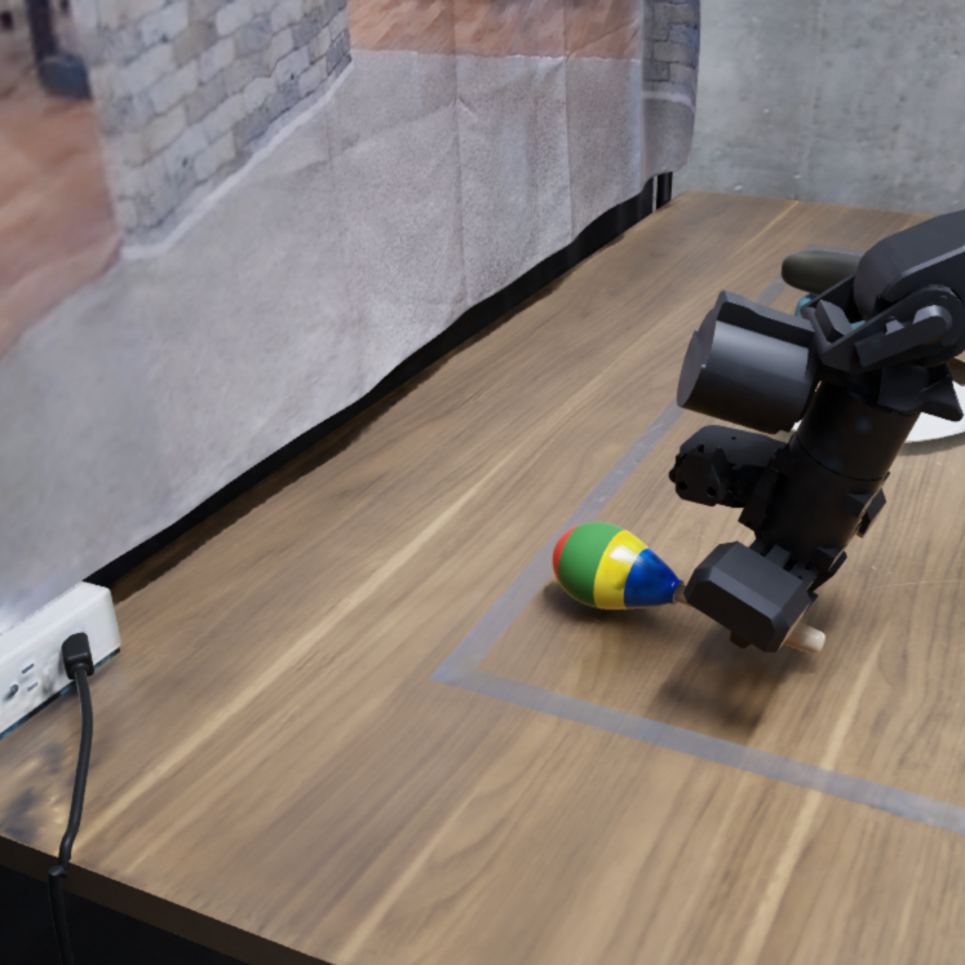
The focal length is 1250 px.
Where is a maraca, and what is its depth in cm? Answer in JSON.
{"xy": [611, 578], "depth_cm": 81.5}
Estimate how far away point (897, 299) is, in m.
0.641
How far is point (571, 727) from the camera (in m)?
0.743
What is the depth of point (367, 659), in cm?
80.4
